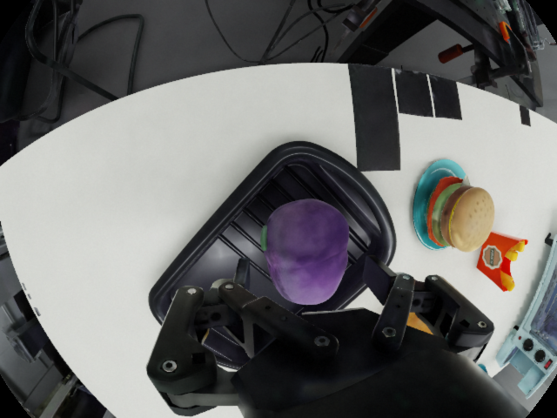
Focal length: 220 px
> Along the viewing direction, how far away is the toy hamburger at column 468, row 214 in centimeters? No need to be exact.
approx. 15 cm
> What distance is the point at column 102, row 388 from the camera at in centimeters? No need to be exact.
approx. 28 cm
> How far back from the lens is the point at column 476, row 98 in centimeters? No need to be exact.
approx. 18 cm
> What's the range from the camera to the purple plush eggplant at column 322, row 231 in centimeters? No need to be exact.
approx. 15 cm
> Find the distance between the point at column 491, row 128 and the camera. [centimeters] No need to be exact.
approx. 19 cm
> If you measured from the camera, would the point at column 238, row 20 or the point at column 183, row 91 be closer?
the point at column 183, row 91
